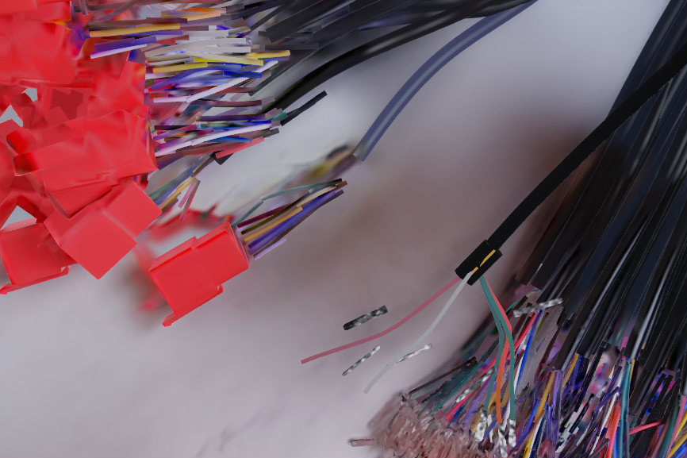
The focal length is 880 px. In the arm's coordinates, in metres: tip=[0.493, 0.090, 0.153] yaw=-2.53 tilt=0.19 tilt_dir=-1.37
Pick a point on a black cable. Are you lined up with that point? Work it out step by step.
Black cable: pixel (582, 152)
Going straight down, the gripper lands at: (300, 61)
Offset right in the image: about 0.087 m
Offset up in the image: about -0.023 m
Image right, in the arm's axes = (cos(yaw), sin(yaw)) = (cos(-2.53), sin(-2.53)) = (-0.819, -0.574)
Image up, in the arm's axes = (-sin(yaw), cos(yaw)) = (0.574, -0.819)
Move = offset right * image right + offset up * image up = 0.087 * (-0.819, -0.574) + (-0.023) * (0.574, -0.819) = (-0.084, -0.031) m
Target = tip + move = (0.493, 0.090) + (-0.084, -0.031) = (0.409, 0.059) m
Distance to move = sqrt((-0.084)^2 + (-0.031)^2) = 0.090 m
Lined up (within 0.02 m)? 0.090 >= 0.02, so no
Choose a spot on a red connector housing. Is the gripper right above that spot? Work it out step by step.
Red connector housing: pixel (193, 263)
Going straight down, the gripper lands at: (300, 61)
Offset right in the image: about -0.033 m
Offset up in the image: about -0.062 m
Image right, in the arm's axes = (cos(yaw), sin(yaw)) = (cos(-2.53), sin(-2.53)) = (-0.819, -0.574)
Image up, in the arm's axes = (-sin(yaw), cos(yaw)) = (0.574, -0.819)
Move = offset right * image right + offset up * image up = -0.033 * (-0.819, -0.574) + (-0.062) * (0.574, -0.819) = (-0.009, 0.070) m
Target = tip + move = (0.493, 0.090) + (-0.009, 0.070) = (0.484, 0.160) m
Distance to move = sqrt((-0.009)^2 + 0.070^2) = 0.071 m
Lined up (within 0.02 m)? 0.071 >= 0.02, so no
